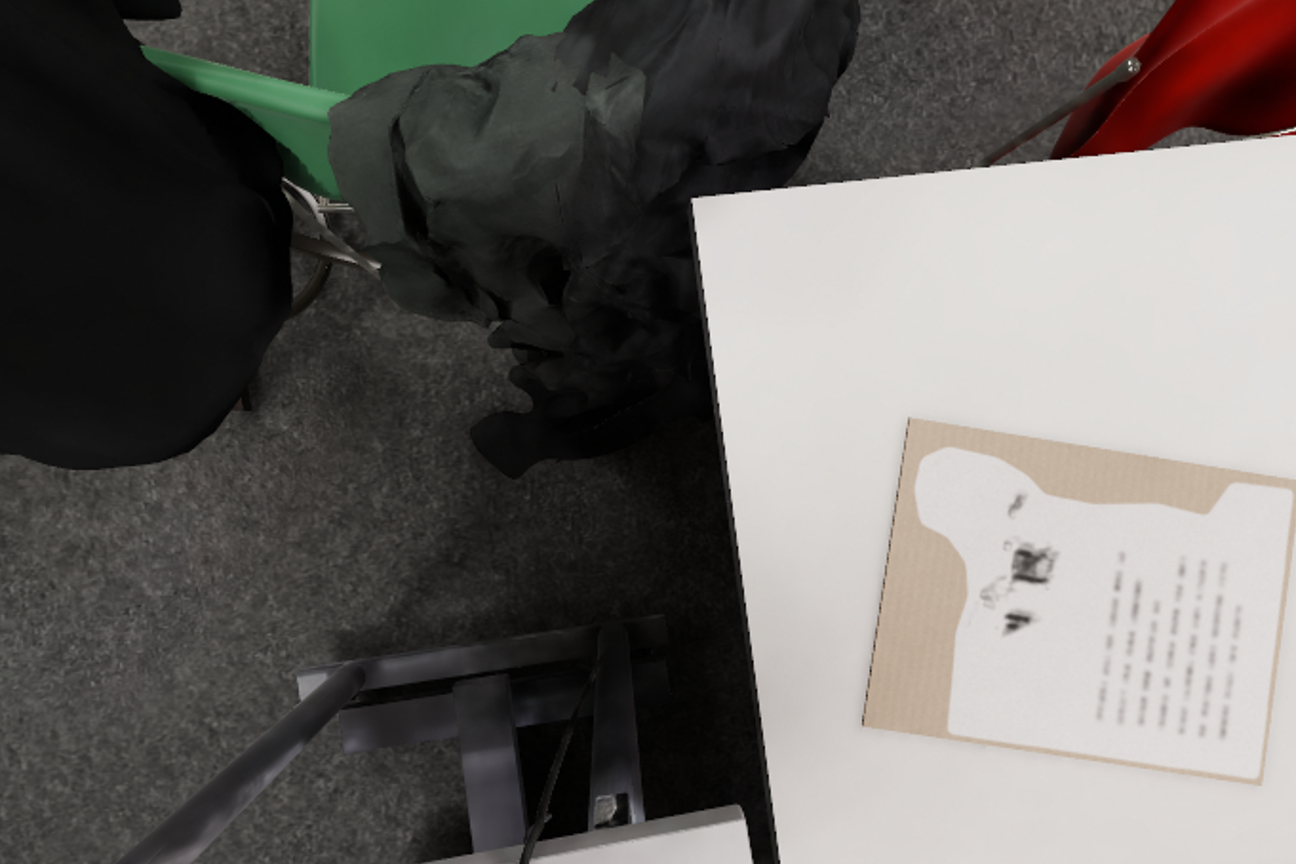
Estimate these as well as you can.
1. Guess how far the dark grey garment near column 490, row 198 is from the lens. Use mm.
Close to 432 millimetres.
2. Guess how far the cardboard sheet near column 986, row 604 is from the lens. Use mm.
Close to 468 millimetres.
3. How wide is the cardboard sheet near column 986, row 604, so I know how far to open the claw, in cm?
Just about 28.9 centimetres.
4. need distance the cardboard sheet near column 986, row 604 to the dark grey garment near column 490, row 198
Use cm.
43.3 centimetres or so.
